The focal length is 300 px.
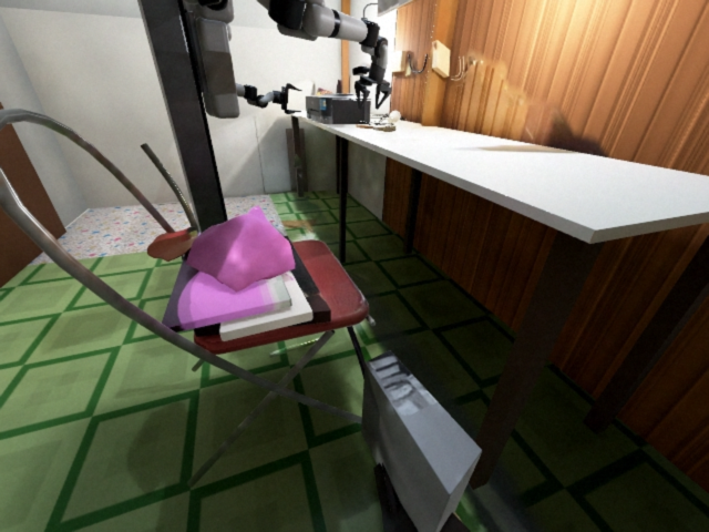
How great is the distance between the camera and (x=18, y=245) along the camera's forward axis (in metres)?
1.535

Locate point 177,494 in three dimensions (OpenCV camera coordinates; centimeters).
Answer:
(-41.7, 54.0, 70.2)

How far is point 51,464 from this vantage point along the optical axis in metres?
0.753

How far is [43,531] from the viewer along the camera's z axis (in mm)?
640

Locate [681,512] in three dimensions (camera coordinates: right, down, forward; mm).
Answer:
(761, 573, 691)

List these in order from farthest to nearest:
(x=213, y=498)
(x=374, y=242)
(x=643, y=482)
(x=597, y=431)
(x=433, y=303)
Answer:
1. (x=374, y=242)
2. (x=433, y=303)
3. (x=597, y=431)
4. (x=643, y=482)
5. (x=213, y=498)

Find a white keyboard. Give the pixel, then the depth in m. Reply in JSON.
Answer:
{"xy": [226, 329], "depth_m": 0.528}

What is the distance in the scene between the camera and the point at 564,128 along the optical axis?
35.35 inches

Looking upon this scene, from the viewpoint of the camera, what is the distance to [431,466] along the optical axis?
50.1 cm

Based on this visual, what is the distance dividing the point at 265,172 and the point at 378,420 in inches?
95.18

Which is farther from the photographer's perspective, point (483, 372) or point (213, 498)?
point (483, 372)

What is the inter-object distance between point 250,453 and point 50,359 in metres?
0.850

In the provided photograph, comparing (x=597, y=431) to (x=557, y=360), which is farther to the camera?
(x=557, y=360)

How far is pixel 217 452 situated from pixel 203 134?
102.5cm

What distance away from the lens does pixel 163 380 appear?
38.42 inches

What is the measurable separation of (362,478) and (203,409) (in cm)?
50.7

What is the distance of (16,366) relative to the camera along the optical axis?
101.5 cm

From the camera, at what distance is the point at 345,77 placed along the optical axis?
2.343 m
